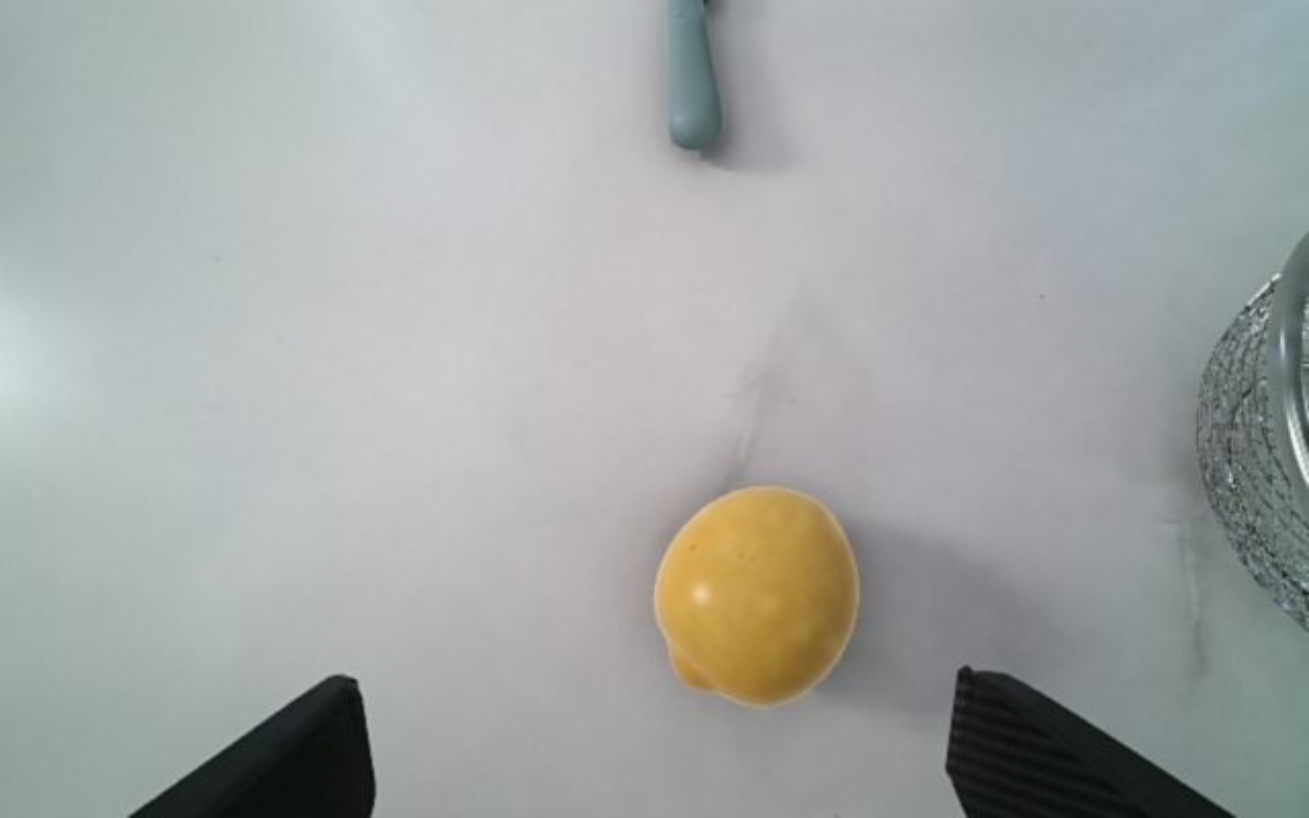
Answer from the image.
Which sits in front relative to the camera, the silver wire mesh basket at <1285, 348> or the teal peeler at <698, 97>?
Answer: Pretty sure it's the silver wire mesh basket.
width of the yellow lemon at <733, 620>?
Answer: Roughly 5.6 cm.
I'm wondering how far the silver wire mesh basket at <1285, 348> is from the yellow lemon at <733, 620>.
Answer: approx 17.2 cm
